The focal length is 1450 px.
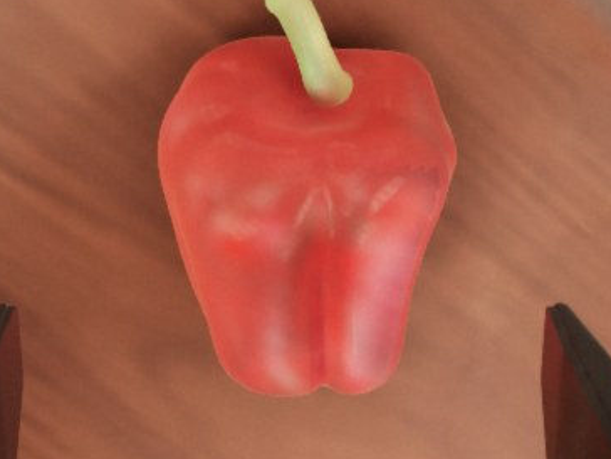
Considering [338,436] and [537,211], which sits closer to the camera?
[537,211]

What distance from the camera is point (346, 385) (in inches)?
10.28

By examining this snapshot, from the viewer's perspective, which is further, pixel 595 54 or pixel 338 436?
pixel 338 436

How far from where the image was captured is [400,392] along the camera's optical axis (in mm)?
307

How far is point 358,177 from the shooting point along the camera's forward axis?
23.3 centimetres

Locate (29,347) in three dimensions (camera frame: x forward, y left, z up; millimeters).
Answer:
(301, 57, -24)

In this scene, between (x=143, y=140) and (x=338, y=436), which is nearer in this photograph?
(x=143, y=140)

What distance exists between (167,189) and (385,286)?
0.134ft

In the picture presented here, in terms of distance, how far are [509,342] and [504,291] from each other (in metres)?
0.012

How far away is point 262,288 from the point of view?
241 millimetres

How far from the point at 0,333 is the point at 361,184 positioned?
0.072 metres

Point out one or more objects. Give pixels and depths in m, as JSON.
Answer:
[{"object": "red bell pepper", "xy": [336, 226], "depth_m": 0.236}]

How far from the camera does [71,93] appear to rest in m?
0.275

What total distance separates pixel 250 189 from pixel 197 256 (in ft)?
0.060

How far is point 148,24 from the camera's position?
26.9 cm

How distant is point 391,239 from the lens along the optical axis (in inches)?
9.38

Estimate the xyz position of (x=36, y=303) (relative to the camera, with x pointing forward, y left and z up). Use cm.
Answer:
(29.6, 5.5, -1.5)

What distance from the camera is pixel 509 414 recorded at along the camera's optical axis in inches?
12.22
